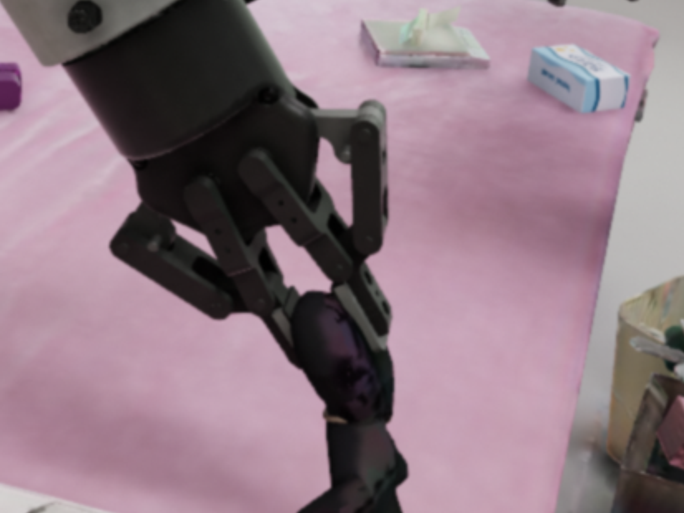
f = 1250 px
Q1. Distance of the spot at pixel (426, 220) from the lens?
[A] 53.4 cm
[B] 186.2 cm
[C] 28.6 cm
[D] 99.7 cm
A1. D

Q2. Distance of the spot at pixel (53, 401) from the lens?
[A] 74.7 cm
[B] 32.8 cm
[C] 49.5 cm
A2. A

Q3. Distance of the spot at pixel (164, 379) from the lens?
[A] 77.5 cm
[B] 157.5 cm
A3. A

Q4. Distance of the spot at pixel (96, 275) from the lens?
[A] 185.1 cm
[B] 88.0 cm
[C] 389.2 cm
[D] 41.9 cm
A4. B

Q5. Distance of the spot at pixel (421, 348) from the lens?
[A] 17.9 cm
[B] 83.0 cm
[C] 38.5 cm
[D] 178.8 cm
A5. B

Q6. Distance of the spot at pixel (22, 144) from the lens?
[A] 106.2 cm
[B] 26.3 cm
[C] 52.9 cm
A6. A

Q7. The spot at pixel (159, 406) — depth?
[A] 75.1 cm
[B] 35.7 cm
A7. A

